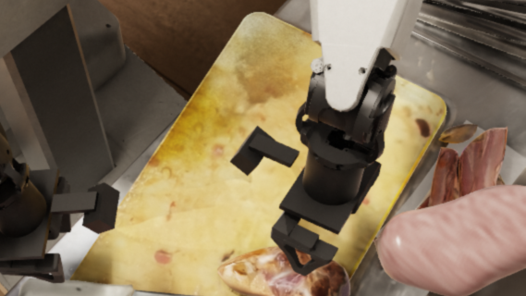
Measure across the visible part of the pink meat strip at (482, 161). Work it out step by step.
Real size ≈ 4.9 cm
Opposite edges: (459, 158), (501, 165)
Apparent size = √((501 − 459)² + (165 − 158)²) = 43 px
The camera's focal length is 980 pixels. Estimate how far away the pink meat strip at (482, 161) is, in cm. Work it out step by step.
Distance = focal length × real size ÷ apparent size = 980 × 4.9 ÷ 43 = 111.7 cm
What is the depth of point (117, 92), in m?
1.901
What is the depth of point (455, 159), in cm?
119.4
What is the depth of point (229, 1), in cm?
224.8
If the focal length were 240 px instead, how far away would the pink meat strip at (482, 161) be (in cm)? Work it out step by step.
Distance = focal length × real size ÷ apparent size = 240 × 4.9 ÷ 43 = 27.3 cm
